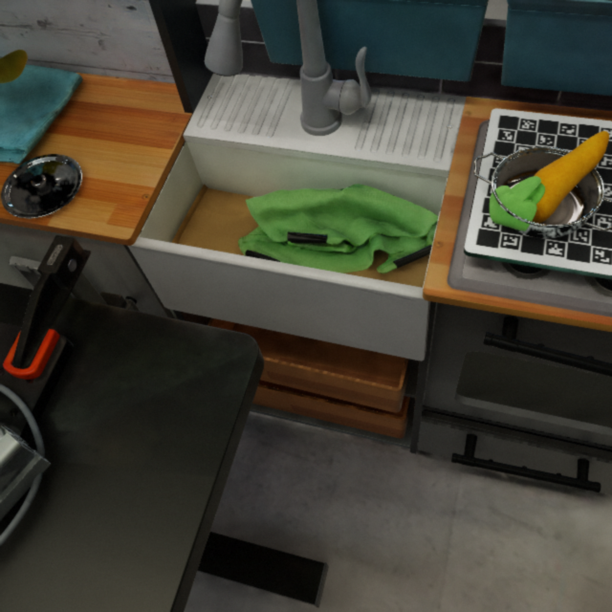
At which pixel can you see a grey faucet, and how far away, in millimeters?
[225,42], 596 millimeters

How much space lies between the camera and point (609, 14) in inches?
22.44

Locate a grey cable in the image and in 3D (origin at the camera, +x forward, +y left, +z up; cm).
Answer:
[38, 447], at (41.6, 17.8, -9.4)

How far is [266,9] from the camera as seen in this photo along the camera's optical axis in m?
0.669

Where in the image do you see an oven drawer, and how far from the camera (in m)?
(552, 466), 0.966 m

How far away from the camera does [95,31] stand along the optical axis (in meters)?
0.779

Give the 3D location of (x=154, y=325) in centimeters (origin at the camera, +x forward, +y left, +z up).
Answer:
(47.4, 11.5, -1.5)

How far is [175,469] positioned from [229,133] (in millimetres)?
466

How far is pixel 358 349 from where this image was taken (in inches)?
38.14

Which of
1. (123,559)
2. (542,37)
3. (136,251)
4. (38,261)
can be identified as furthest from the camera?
(38,261)

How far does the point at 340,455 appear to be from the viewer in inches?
44.26

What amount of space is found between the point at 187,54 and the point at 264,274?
0.289 meters

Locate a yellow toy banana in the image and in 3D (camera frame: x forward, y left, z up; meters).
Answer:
(16, 58), at (0.755, 0.349, 0.298)

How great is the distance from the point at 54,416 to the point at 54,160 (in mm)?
429

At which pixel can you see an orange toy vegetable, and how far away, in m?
[537, 201], 0.560 m

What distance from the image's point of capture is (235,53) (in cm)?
60.7

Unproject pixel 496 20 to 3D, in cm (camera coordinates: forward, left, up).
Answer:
(66.0, -20.1, 30.1)

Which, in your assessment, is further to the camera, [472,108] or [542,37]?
[472,108]

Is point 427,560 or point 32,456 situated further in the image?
point 427,560

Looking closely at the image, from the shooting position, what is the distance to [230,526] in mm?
1084

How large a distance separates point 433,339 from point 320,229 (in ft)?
0.623

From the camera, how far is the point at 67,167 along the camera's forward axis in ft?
2.481

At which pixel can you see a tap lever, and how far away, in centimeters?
[360, 97], 69.0 centimeters
